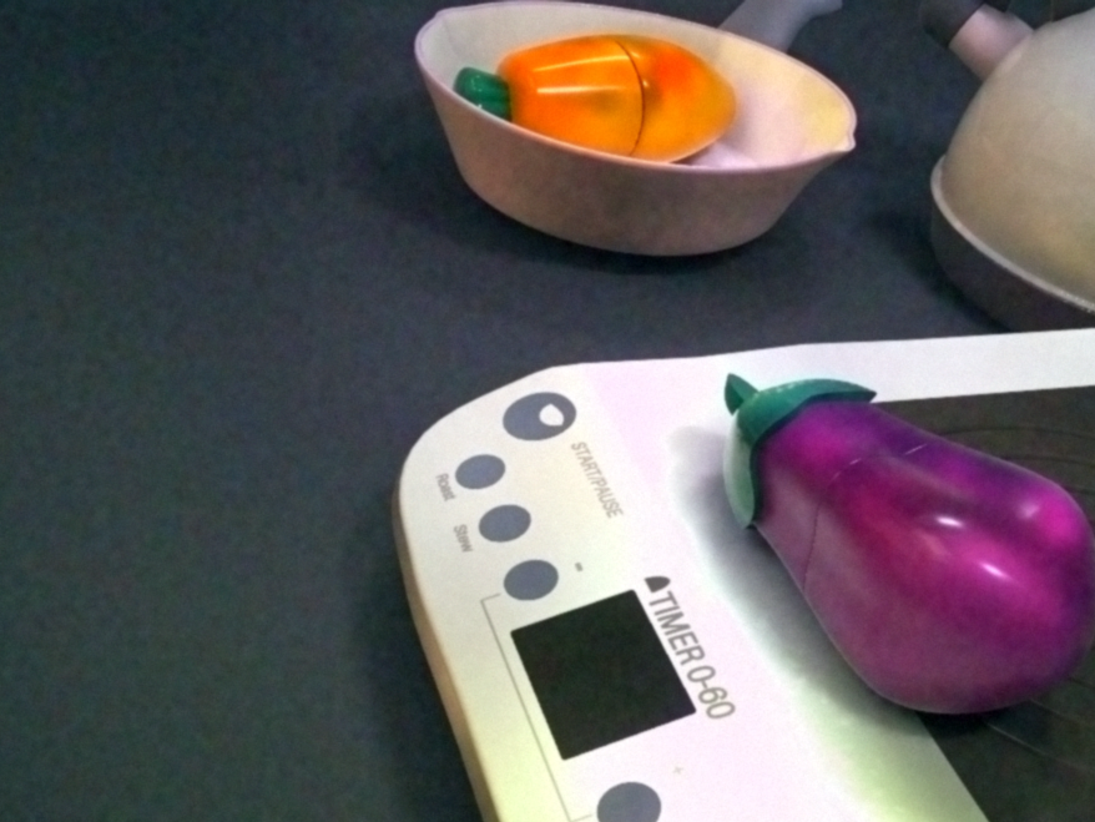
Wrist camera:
is the purple eggplant thinner than 0.6 inches across
Return a boolean. Answer: false
